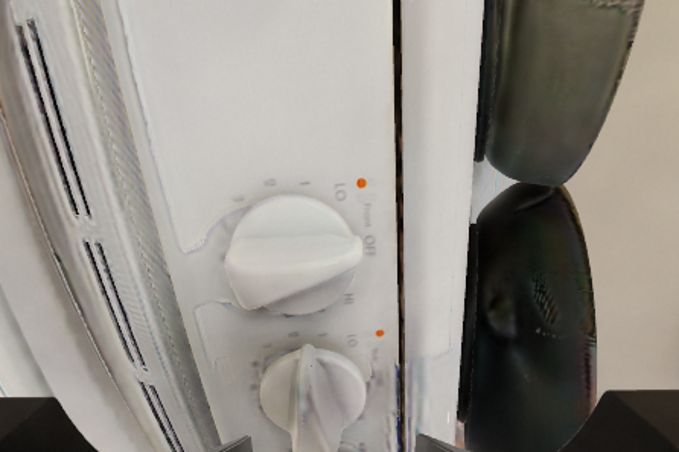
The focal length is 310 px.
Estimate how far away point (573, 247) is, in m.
0.181
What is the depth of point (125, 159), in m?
0.135
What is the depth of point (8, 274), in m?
0.203
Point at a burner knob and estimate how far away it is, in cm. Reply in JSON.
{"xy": [279, 267], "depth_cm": 10.2}
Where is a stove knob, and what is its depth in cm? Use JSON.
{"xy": [309, 413], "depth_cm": 12.2}
